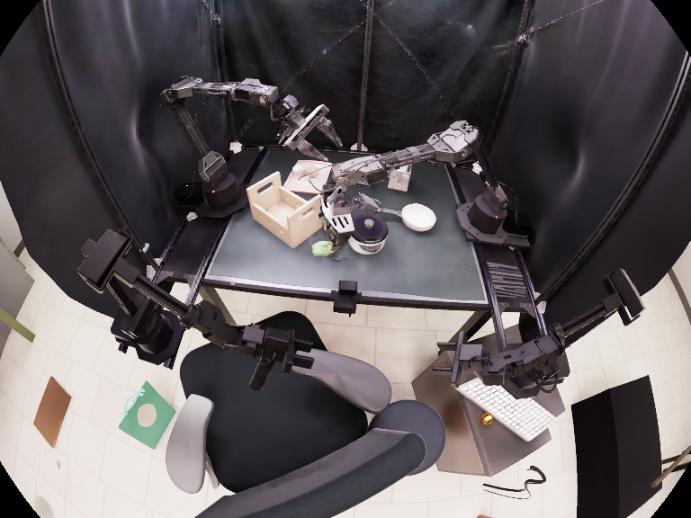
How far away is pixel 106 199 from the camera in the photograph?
488mm

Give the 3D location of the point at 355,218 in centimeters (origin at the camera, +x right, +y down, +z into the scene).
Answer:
(3.1, -12.1, 81.1)

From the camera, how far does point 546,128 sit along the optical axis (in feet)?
2.292

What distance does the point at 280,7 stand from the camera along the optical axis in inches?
27.66

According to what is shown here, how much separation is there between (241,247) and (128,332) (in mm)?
430

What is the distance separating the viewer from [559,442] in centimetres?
100.0

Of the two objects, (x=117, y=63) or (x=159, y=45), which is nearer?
(x=117, y=63)

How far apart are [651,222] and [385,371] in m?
1.282

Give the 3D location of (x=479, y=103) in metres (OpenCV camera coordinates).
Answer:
(0.566, -0.657, 0.945)

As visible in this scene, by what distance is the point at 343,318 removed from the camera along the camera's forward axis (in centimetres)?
151.2

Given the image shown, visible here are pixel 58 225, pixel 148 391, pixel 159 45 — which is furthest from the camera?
pixel 148 391

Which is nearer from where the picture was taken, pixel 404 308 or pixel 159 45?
pixel 159 45

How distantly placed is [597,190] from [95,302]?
1.332 metres

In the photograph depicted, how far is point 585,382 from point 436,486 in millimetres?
1224

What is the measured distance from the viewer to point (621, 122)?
0.350 metres

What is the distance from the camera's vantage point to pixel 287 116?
1.980 ft

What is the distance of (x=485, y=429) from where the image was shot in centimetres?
70.6
